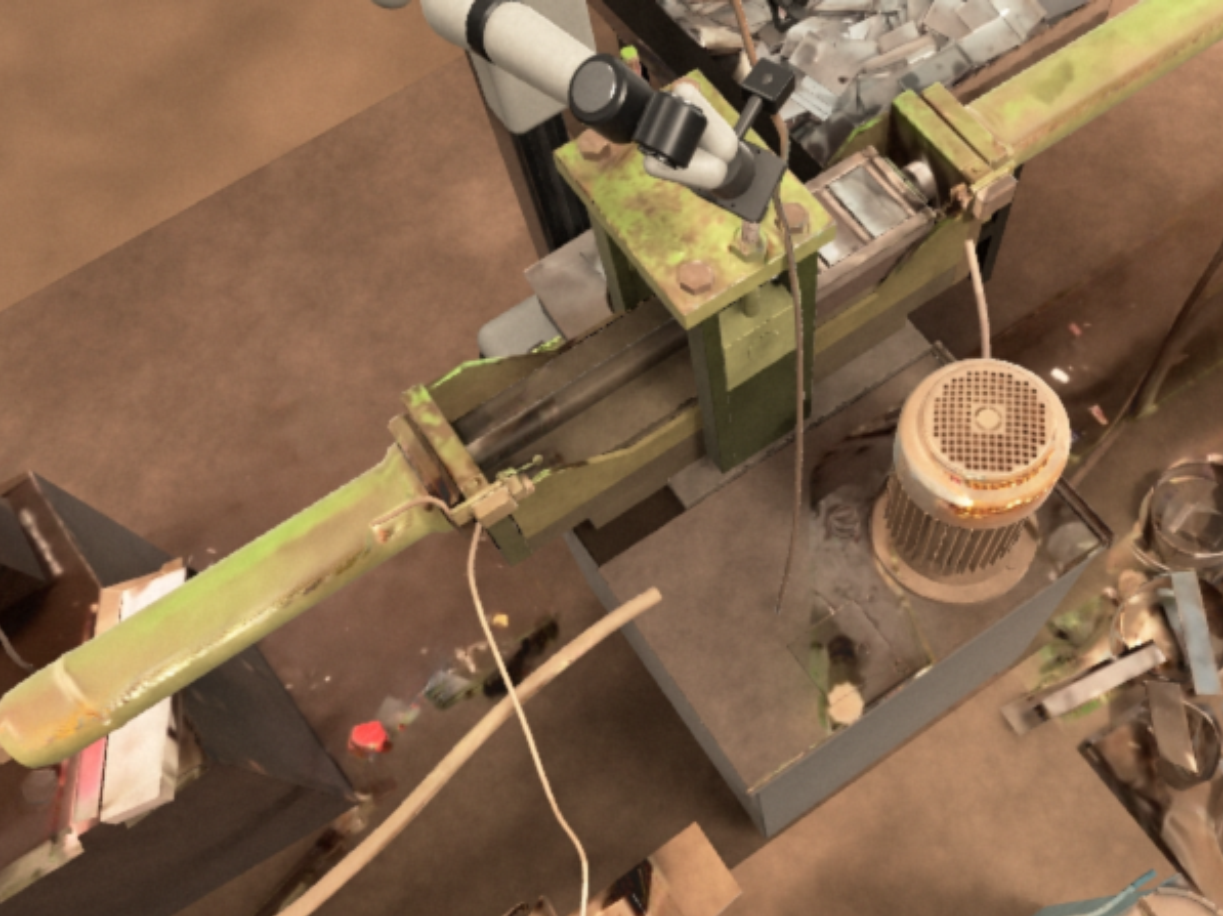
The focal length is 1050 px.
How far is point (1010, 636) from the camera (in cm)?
182.2
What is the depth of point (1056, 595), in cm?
174.6
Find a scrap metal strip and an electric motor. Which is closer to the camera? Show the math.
Scrap metal strip: pixel (1072, 691), depth ≈ 213.6 cm
Electric motor: pixel (943, 533), depth ≈ 138.4 cm
Compare the depths: 138.4 < 213.6
Closer to the camera: electric motor
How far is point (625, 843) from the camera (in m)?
2.144
